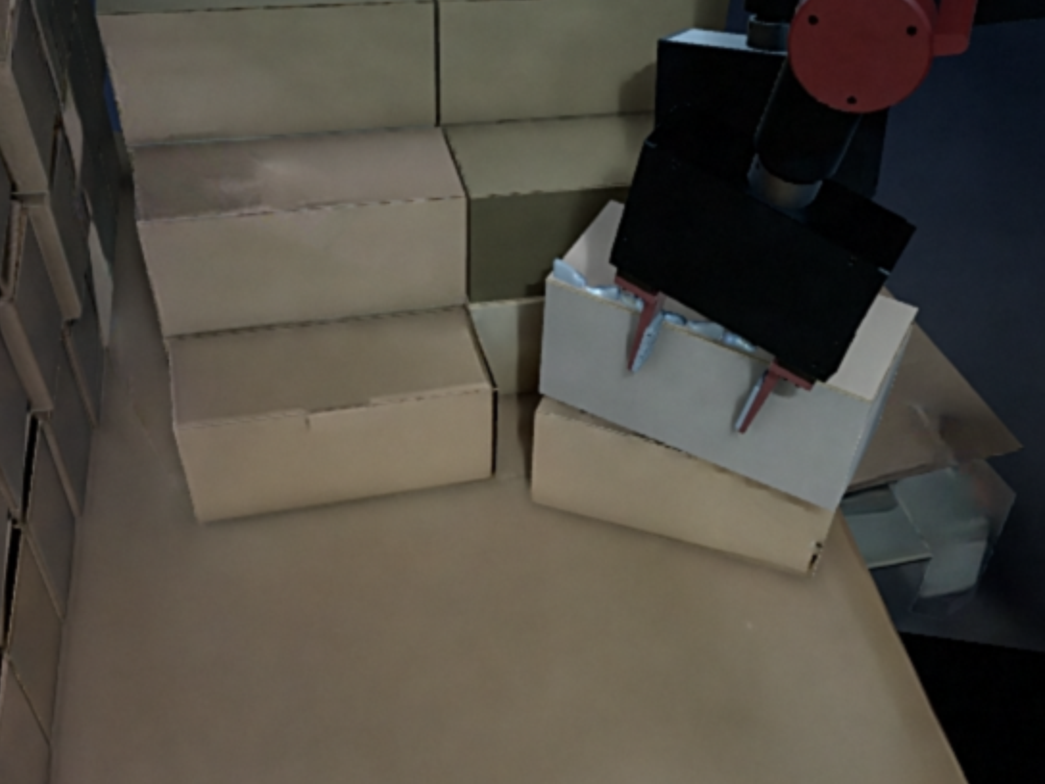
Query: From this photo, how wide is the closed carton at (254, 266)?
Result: Somewhere near 12.9 centimetres.
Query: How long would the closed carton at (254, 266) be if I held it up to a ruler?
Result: 21.6 centimetres or so.
